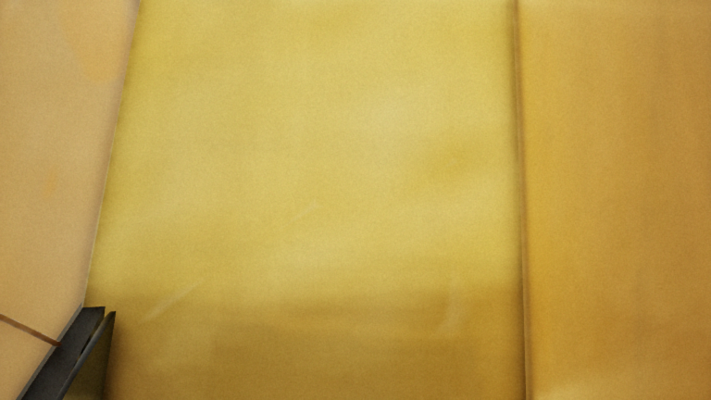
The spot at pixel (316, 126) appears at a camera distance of 7.6cm.
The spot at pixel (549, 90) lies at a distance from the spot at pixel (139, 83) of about 4.2cm.
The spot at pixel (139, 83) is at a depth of 7.7cm.
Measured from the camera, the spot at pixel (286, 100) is 7.7cm away.
